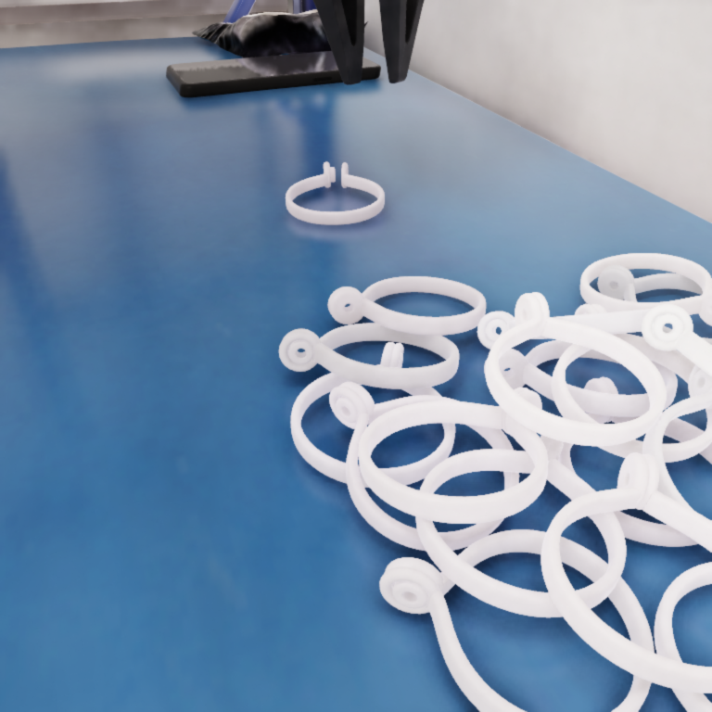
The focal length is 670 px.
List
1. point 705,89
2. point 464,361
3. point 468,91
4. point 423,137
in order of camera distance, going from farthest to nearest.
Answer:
point 468,91
point 423,137
point 705,89
point 464,361

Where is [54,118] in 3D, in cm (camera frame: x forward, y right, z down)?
(45.9, -20.8, -16.4)

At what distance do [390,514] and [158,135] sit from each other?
0.340m

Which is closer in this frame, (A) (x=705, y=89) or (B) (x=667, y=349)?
(B) (x=667, y=349)

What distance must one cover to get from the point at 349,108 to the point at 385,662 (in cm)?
41.2

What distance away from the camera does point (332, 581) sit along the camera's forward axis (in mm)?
149

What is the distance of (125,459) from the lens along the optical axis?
0.181 metres

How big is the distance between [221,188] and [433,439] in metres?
0.215

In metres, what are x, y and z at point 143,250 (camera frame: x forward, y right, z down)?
(0.287, -0.092, -0.045)

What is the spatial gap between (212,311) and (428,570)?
142 millimetres

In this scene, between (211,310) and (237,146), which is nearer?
(211,310)

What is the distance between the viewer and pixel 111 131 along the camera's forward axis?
43.2cm

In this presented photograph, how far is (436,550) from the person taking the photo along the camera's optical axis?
0.453 feet

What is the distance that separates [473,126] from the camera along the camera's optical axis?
17.27 inches

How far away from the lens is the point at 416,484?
0.174 metres

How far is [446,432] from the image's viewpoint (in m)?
0.180

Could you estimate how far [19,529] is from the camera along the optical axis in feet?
0.529

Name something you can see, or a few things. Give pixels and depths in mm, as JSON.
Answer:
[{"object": "white plastic ring", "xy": [380, 377], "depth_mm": 186}, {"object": "closed white ring", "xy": [527, 323], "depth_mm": 182}]
